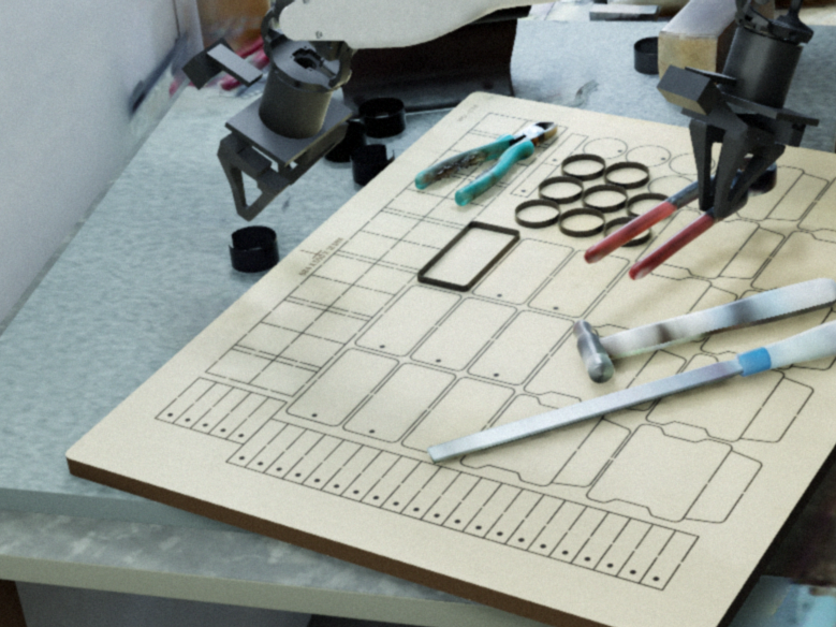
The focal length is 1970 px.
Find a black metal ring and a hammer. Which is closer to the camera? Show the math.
Black metal ring: pixel (268, 257), depth ≈ 182.2 cm
Hammer: pixel (798, 304), depth ≈ 162.2 cm
Comparison: 162.2 < 182.2
Answer: hammer
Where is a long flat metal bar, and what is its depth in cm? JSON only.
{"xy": [807, 348], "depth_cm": 156.6}
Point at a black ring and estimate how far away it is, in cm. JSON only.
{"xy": [376, 106], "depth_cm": 204.7}
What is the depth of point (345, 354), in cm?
166.5
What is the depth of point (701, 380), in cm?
155.5
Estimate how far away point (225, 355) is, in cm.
168.3
